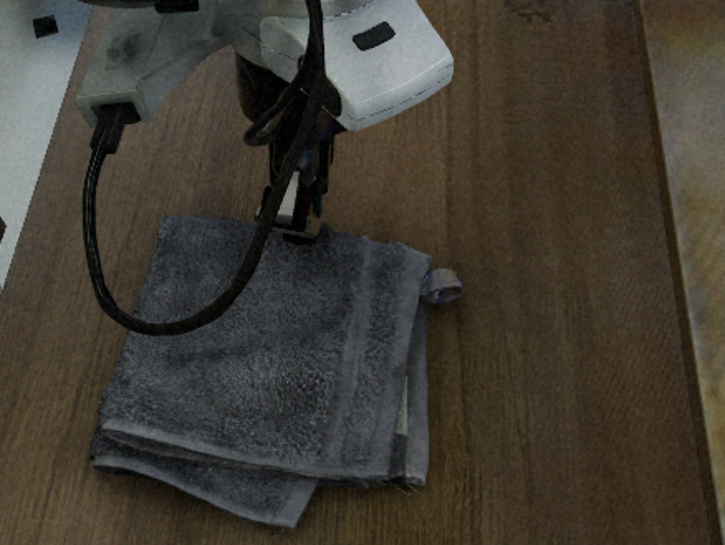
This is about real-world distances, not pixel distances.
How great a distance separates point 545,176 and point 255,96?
0.282m

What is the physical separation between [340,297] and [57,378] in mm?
178

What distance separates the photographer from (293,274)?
702mm

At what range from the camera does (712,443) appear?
516 mm

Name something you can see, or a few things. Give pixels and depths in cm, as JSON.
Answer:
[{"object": "gray cloth", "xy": [168, 408], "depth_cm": 63.3}]

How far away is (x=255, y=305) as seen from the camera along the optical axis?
0.685 metres

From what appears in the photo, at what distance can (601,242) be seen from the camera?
2.490 ft

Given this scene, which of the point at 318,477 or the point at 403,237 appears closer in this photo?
the point at 318,477

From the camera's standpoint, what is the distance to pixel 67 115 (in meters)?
0.810

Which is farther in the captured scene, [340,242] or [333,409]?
[340,242]

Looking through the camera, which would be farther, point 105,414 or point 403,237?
point 403,237

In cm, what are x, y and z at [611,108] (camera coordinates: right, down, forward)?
(19.1, -12.6, 84.2)

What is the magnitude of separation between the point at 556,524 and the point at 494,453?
0.183 ft

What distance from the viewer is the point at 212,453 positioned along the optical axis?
0.621 meters

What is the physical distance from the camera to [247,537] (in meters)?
0.615

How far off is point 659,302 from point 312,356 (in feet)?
0.794

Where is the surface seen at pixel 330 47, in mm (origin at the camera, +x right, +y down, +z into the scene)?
(-15, -106, 520)

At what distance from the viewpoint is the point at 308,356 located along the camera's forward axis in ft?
2.134
